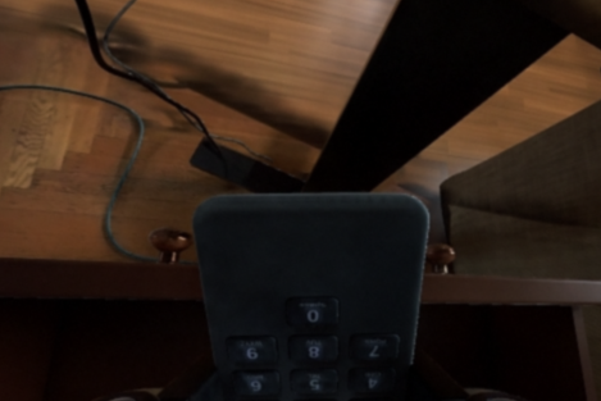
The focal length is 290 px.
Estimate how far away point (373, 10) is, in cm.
102.2
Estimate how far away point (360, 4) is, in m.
1.015
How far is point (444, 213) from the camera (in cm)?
83.8
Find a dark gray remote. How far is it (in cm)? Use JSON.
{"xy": [287, 352], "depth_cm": 6.2}
